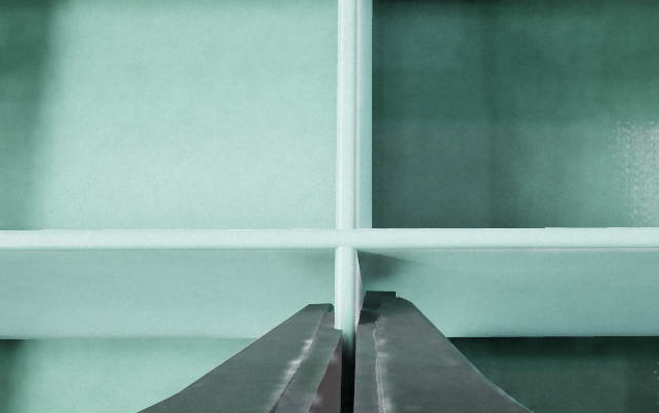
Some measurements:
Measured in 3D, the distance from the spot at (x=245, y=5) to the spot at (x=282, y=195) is 1.4 inches.
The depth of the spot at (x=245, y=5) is 6.0 inches.
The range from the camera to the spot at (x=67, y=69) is 6.0 inches.
